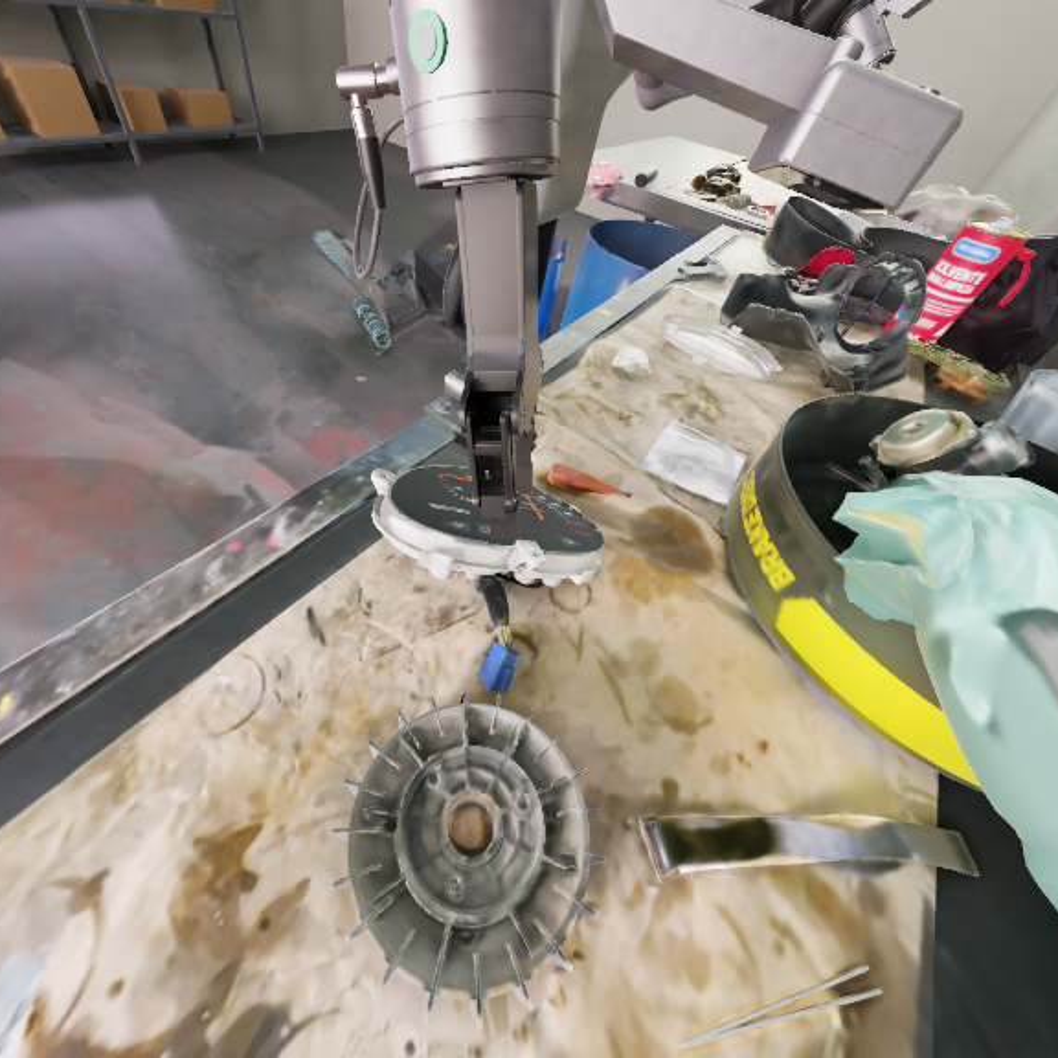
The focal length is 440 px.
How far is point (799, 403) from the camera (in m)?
0.645
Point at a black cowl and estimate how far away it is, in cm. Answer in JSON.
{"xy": [768, 311], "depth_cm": 68.7}
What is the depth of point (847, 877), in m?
0.278
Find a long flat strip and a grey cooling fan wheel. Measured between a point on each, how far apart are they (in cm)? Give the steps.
Long flat strip: at (794, 832), depth: about 28.7 cm
Grey cooling fan wheel: at (483, 904), depth: about 22.2 cm
Offset in the image plane: about 20.2 cm
Depth offset = 28.7 - 22.2 = 6.5 cm
Total distance = sqrt(offset in the image plane^2 + depth offset^2) = sqrt(20.2^2 + 6.5^2) = 21.2 cm
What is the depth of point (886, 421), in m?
0.492
